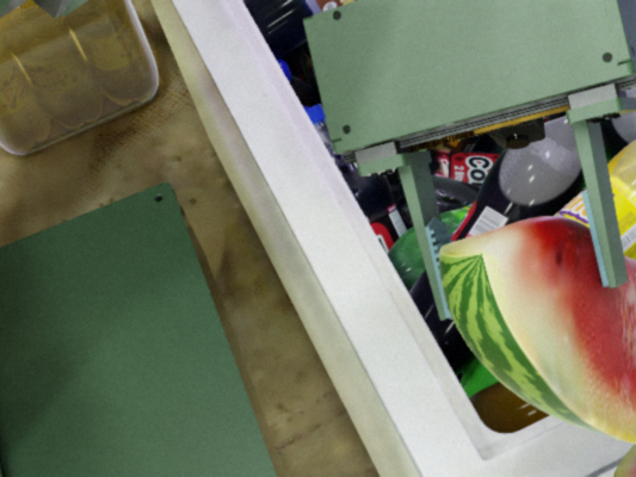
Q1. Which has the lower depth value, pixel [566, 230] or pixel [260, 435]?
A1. pixel [566, 230]

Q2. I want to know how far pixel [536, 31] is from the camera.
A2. 0.587 m

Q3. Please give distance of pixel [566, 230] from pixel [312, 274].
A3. 0.535 m

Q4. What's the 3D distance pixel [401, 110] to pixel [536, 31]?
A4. 0.076 m

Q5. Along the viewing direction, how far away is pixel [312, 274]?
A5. 1.102 m

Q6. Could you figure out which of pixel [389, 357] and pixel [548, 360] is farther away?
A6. pixel [389, 357]

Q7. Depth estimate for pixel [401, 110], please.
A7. 0.621 m

